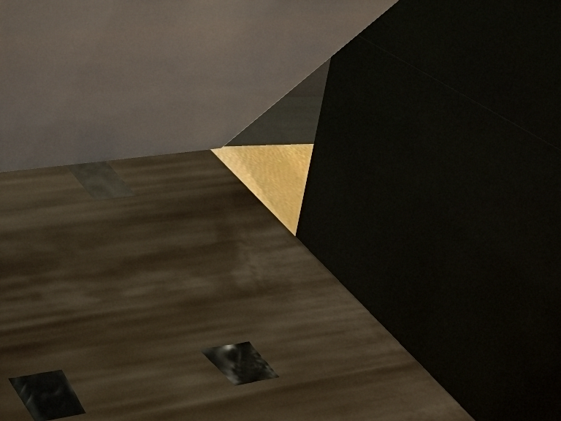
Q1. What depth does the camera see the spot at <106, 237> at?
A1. 45.1 cm.

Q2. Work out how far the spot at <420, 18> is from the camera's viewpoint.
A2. 57.1 cm.

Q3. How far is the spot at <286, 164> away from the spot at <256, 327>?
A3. 51.4 cm.

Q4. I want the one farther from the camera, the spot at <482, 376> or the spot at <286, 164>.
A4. The spot at <286, 164>.

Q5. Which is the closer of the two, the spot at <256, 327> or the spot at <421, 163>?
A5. The spot at <256, 327>.

